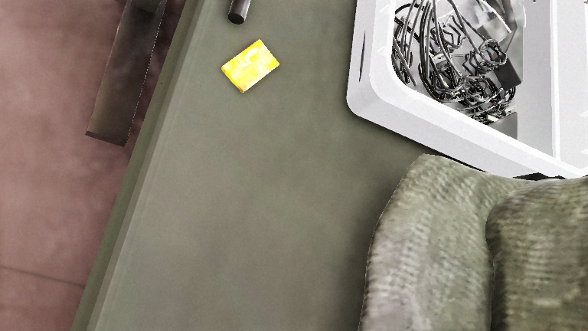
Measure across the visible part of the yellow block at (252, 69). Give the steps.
Actual size ≈ 4.5 cm
Endpoints: (240, 53), (260, 79)
Size in pixels = √((260 − 240)² + (79 − 53)²) = 33 px
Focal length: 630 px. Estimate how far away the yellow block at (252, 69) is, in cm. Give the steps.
Depth = focal length × actual size / size in pixels = 630 × 4.5 / 33 = 85.9 cm
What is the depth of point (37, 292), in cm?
108.2
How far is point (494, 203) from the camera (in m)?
0.860
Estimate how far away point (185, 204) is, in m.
0.788
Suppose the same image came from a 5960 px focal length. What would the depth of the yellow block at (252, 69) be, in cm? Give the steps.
Depth = focal length × actual size / size in pixels = 5960 × 4.5 / 33 = 812.7 cm
